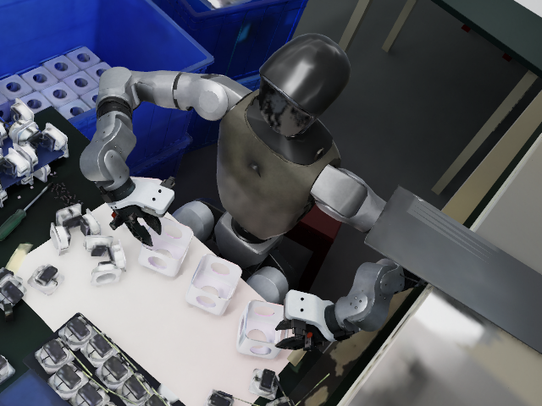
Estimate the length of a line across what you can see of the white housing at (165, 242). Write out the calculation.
Physical size ≈ 10.3 cm
Edge pixels: (154, 271), (175, 221)
Apparent size = √((175 − 154)² + (271 − 221)²) = 54 px
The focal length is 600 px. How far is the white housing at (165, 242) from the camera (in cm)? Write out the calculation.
Distance from the camera = focal length × physical size ÷ apparent size = 600 × 10.3 ÷ 54 = 114.4 cm
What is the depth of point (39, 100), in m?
1.759
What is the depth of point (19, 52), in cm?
179.0
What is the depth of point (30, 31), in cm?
176.5
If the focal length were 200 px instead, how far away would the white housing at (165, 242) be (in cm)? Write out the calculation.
Distance from the camera = focal length × physical size ÷ apparent size = 200 × 10.3 ÷ 54 = 38.1 cm
